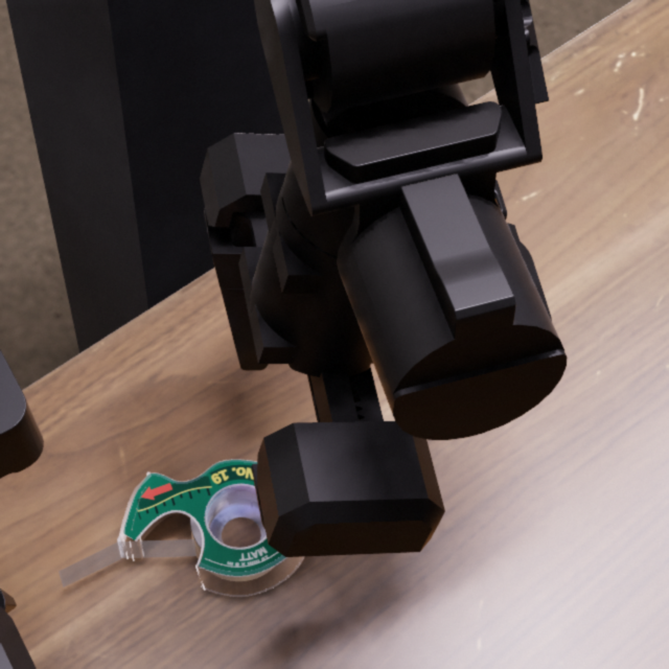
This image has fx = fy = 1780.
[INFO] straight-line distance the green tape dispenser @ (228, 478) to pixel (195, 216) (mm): 558
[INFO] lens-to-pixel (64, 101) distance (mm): 1245
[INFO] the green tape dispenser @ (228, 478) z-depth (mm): 783
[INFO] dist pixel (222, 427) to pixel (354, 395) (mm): 171
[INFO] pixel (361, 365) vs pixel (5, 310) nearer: pixel (361, 365)
